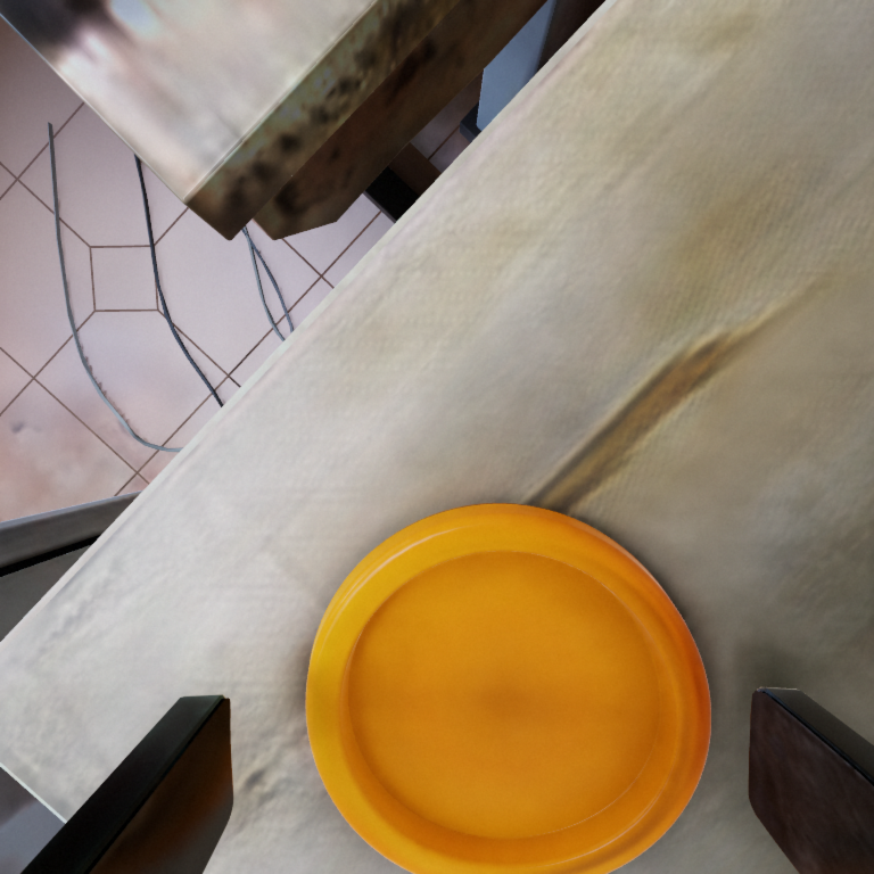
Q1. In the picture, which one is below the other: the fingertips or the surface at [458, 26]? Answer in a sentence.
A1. The fingertips appear below the surface at [458, 26] in the picture.

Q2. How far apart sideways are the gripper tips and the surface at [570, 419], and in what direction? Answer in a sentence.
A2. My estimate is 1.8 cm right.

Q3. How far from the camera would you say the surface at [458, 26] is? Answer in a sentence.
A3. Its depth is about 16.3 cm.

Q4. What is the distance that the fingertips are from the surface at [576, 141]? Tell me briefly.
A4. 10.9 cm.

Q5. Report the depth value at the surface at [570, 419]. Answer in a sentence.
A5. I'd say 7.6 cm.

